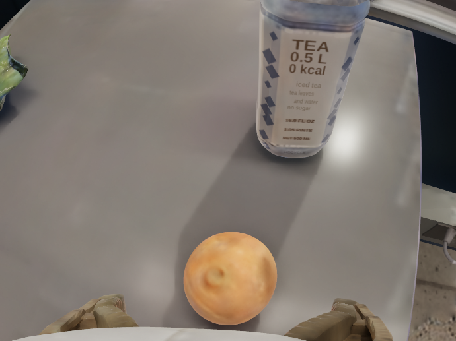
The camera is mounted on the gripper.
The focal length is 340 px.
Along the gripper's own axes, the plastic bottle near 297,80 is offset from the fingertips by 4 centimeters to the right, 13 centimeters up and 2 centimeters forward.
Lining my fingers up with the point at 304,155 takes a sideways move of 5 centimeters to the right.
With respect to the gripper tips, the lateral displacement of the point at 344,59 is 7 centimeters to the right.
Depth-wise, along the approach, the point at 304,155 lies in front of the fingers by 10 centimeters.
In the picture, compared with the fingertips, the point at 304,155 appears higher.
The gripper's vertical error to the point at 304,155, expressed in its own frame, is 10 centimeters up.
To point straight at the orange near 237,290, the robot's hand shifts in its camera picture up.
